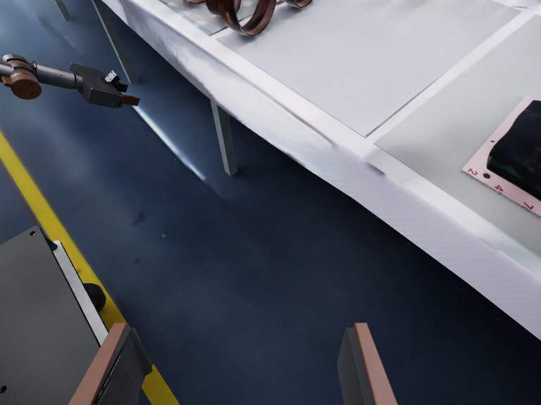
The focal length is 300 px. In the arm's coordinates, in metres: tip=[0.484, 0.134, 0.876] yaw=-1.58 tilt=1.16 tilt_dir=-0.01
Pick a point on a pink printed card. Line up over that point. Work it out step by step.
Pink printed card: pixel (488, 176)
Where the gripper would land: (267, 384)
Error right in the image: about 0.313 m
Error up in the image: about 0.238 m
Image right, in the arm's axes = (cos(yaw), sin(yaw)) = (cos(-1.58), sin(-1.58)) = (-0.009, -1.000)
Image up, in the arm's axes = (-sin(yaw), cos(yaw)) = (1.000, -0.009)
Move = error right * image right + error up * image up = 0.313 * (-0.009, -1.000) + 0.238 * (1.000, -0.009) = (0.235, -0.315) m
Target = tip + move = (0.484, 0.134) + (0.235, -0.315) = (0.719, -0.181) m
Distance to move = sqrt(0.235^2 + (-0.315)^2) = 0.393 m
Lined up before the move (within 0.02 m)? 0.393 >= 0.02, so no
